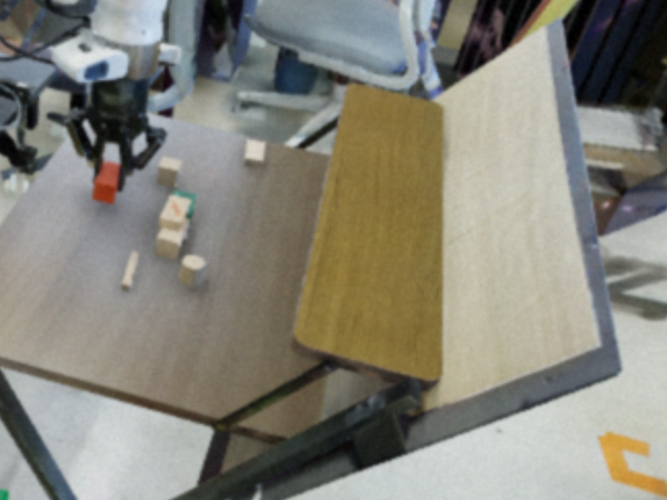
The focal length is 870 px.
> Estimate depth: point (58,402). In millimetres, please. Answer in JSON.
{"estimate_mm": 1769}
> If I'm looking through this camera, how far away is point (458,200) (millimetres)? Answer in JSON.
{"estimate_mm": 1129}
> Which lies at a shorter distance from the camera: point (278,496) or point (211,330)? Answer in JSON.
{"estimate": "point (278,496)"}
